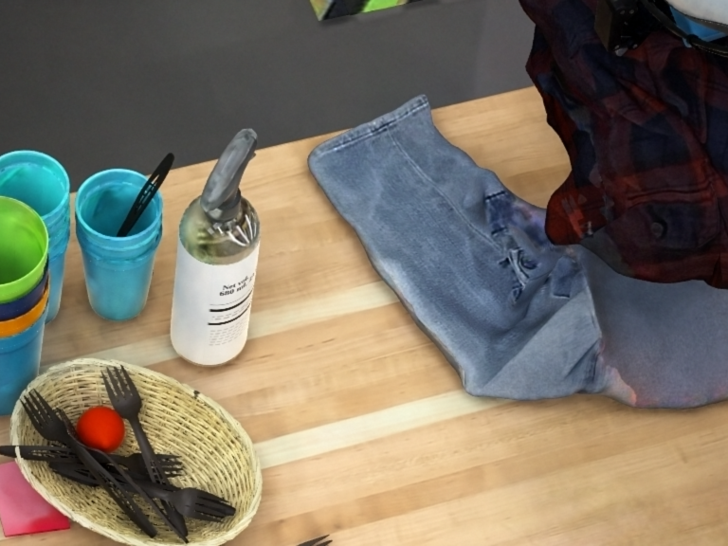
Roughly how far is the dark fork at pixel (76, 437) from the dark red plaid shirt at pixel (679, 212) in the actual scene? No need to be exact. Say it as you would aloud. Answer: fifty-five centimetres
Report the depth value at the surface at (445, 295). No need to be exact. Say it as you would aloud. Answer: two hundred thirty-three centimetres
what is distance of the blue jeans at pixel (536, 298) to the camera
No need to be exact. Say it as you would aloud. Answer: two hundred twenty-eight centimetres
Please compute the straight-line distance between the spray bottle at pixel (218, 285) and the blue jeans at pixel (536, 298). No need to be exact. Say it as you would aloud. Answer: thirty centimetres
distance from camera to the spray bottle at pixel (218, 285)? No need to be exact. Say it as you would aloud. Answer: two hundred seventeen centimetres
Give an estimate of the distance between the surface at (684, 66) and the surface at (586, 286). No need to be exact. Say it as you would aloud. Answer: twenty-six centimetres
